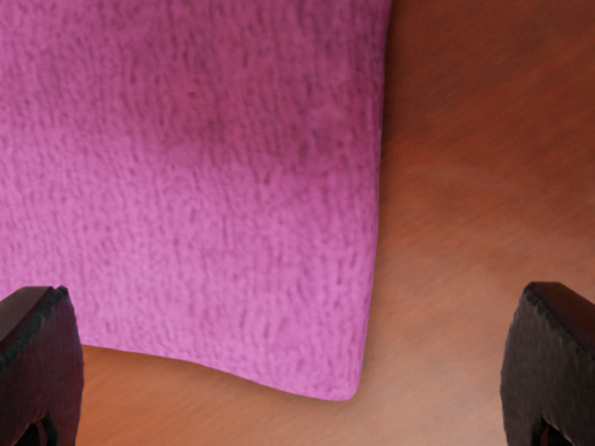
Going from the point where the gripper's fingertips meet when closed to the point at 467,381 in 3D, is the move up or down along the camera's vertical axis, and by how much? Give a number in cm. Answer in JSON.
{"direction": "down", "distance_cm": 2.6}

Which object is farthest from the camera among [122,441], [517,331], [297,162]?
[122,441]

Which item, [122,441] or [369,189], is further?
[122,441]

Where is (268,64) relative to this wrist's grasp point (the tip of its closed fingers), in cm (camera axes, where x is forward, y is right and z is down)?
(9.2, -0.6, -4.7)

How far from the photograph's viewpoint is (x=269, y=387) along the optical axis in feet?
0.664

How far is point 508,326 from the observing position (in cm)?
18.8

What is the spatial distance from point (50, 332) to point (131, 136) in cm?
12.1

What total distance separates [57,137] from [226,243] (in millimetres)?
51

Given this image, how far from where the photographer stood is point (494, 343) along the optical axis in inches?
7.43

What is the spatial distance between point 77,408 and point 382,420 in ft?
0.392

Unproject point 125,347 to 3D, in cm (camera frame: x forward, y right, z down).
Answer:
(20.2, -4.4, 3.2)

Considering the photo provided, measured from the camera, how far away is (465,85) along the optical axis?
0.188 metres

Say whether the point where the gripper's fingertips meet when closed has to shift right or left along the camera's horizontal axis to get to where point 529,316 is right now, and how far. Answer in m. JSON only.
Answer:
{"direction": "right", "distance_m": 0.024}

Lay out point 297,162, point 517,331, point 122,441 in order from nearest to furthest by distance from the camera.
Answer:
point 517,331
point 297,162
point 122,441

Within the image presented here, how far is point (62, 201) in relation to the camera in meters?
0.202

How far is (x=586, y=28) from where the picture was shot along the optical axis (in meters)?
0.181

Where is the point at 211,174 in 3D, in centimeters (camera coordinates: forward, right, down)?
(19.0, -2.1, -1.2)

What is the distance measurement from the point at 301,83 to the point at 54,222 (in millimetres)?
75

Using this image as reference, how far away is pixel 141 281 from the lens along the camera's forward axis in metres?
0.199

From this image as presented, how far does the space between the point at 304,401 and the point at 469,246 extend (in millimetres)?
56

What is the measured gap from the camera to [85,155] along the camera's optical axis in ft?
0.648

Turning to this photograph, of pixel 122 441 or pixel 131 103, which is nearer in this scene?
pixel 131 103

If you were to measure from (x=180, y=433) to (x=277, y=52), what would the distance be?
0.333 feet

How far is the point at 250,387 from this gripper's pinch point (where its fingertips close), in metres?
0.120

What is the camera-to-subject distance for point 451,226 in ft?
0.623

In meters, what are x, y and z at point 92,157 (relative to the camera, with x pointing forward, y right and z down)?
(0.197, -0.051, -0.016)
